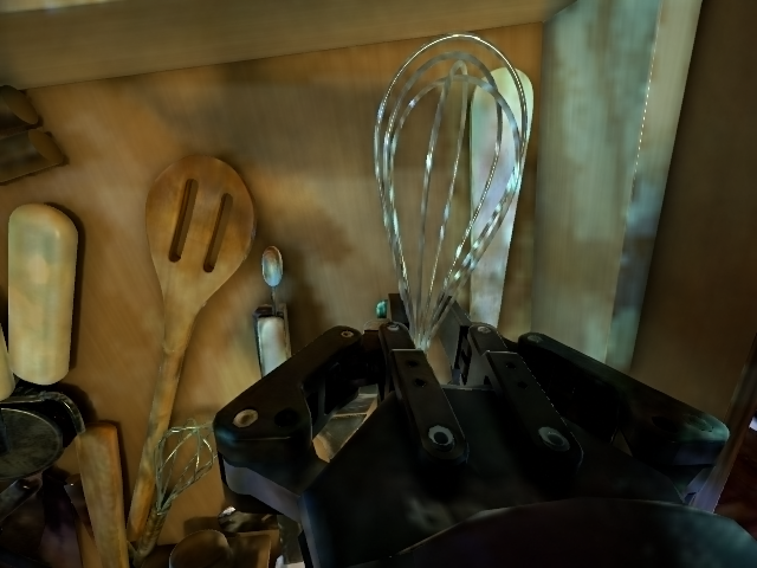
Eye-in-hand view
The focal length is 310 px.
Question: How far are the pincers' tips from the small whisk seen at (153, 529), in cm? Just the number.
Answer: 27.1

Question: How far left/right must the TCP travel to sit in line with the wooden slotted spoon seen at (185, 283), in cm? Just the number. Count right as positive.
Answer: -13.3

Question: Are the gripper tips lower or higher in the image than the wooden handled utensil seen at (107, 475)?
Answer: higher

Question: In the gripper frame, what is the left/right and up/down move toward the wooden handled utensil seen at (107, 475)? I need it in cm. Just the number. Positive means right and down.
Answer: -21.2, 13.0

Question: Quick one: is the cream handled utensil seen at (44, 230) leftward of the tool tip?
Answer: yes

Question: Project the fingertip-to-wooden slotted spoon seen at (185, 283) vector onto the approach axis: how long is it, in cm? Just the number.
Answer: 2.2

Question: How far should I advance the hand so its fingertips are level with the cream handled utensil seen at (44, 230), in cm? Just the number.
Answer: 1.3

